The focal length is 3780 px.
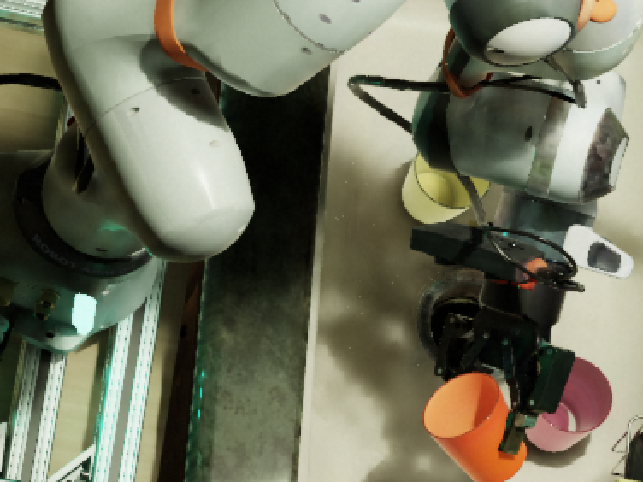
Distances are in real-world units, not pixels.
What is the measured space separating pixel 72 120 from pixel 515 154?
38.1 centimetres

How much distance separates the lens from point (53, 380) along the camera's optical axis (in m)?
3.330

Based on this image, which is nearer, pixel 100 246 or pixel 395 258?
pixel 100 246

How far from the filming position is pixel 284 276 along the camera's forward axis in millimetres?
3347

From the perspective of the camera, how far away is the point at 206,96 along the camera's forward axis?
119.15 inches

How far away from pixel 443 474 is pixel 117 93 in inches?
27.64

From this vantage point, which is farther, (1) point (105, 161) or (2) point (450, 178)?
(2) point (450, 178)

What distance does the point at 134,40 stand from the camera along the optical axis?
2988 mm

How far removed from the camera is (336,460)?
353.0 cm

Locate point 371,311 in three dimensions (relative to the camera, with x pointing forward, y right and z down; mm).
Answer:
(3597, 48, 68)

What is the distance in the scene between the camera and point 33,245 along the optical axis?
3232mm

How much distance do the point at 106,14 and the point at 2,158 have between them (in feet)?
1.038

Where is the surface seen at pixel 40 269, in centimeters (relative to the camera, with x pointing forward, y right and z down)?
(324.9, -24.1, 2.4)

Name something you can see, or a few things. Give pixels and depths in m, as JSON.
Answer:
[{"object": "orange cup", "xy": [471, 423], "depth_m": 3.411}]

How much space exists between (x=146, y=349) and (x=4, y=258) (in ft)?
0.583

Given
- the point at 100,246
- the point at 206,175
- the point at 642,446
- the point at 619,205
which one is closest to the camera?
the point at 206,175

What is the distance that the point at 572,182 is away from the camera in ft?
10.667

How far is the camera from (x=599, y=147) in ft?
10.650
